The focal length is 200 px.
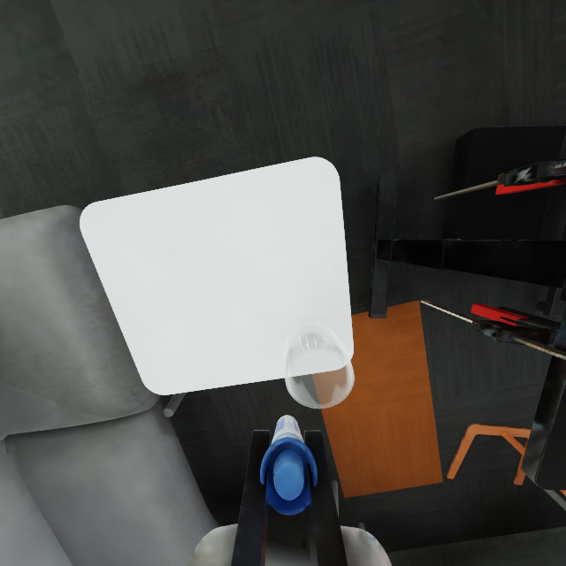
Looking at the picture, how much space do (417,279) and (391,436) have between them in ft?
3.05

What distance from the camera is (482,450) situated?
3.771ft

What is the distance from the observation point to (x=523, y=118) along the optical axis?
806 millimetres

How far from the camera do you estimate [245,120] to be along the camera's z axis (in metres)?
0.83

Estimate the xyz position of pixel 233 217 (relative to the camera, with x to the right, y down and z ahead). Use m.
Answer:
(-0.077, -0.102, 0.307)

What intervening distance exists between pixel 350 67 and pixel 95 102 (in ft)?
3.51

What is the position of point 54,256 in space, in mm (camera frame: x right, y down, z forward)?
(-607, -69, 519)

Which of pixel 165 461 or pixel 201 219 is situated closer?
pixel 201 219

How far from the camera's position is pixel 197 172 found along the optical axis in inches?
34.37

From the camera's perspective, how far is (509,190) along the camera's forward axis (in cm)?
31.9

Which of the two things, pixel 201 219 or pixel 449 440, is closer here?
pixel 201 219

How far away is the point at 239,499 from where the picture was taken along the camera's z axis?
126.5cm

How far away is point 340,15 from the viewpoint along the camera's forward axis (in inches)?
29.54

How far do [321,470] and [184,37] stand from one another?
131.7cm

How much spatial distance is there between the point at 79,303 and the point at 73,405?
0.33 m

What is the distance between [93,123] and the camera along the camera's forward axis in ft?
2.76

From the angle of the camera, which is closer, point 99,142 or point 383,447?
point 99,142
